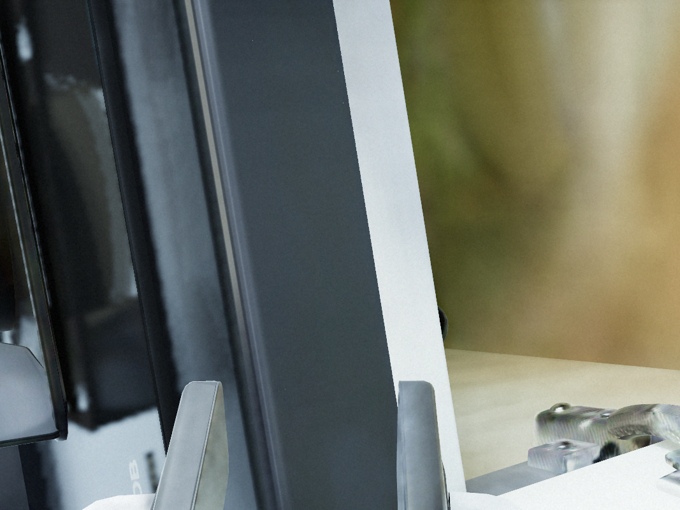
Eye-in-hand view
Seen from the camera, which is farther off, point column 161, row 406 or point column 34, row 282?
point column 34, row 282
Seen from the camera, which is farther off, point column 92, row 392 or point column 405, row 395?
point column 92, row 392
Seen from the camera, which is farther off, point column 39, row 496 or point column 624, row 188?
point column 39, row 496
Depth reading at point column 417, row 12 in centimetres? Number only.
64.9
